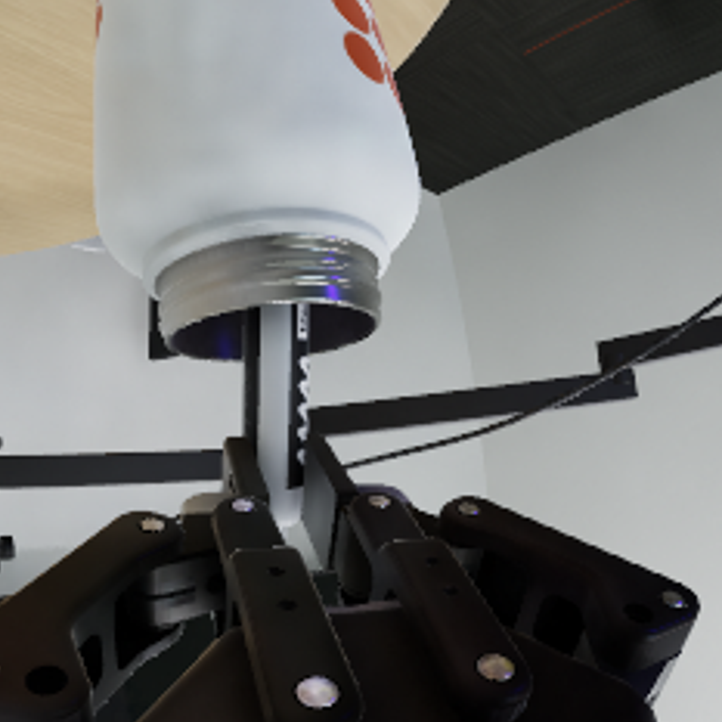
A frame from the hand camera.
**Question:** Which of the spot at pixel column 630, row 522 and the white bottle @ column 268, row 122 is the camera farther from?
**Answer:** The spot at pixel column 630, row 522.

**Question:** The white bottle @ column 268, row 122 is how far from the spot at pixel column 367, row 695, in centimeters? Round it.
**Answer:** 11cm.

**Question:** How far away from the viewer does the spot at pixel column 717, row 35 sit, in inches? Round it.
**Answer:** 53in.

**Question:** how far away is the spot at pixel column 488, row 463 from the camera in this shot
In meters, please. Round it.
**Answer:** 1.95m.

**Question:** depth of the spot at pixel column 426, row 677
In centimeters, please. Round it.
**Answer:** 8cm.

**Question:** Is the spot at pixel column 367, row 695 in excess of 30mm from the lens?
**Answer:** Yes.

